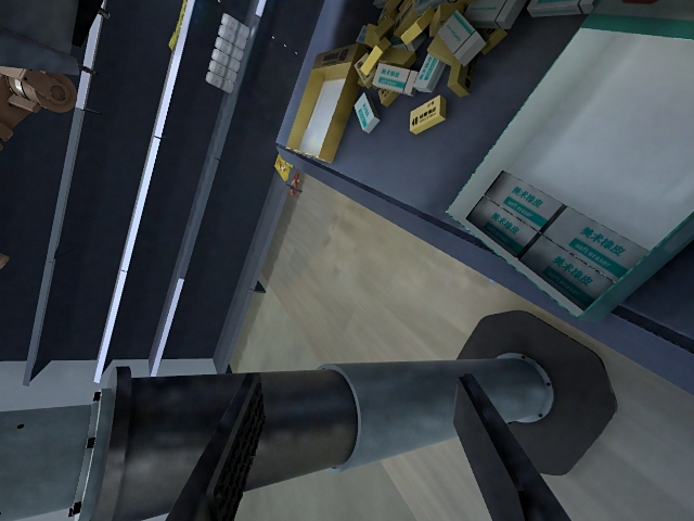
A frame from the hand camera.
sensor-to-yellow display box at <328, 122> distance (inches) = 19.3
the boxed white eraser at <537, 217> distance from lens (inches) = 8.4
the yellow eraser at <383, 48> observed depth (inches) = 13.8
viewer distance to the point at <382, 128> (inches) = 15.1
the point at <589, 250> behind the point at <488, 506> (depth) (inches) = 3.2
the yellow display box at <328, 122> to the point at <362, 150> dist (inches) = 4.7
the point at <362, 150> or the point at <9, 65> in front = point at <9, 65>
